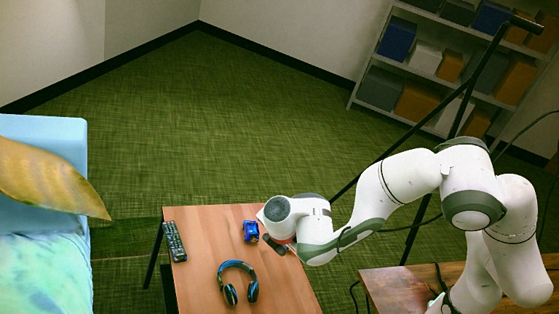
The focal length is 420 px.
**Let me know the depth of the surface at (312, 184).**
around 2.64 metres

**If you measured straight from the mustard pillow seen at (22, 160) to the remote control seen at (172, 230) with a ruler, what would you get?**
around 0.51 metres

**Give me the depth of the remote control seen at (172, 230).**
around 1.42 metres

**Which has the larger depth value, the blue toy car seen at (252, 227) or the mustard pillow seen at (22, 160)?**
the blue toy car

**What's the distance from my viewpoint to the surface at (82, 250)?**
around 1.34 metres

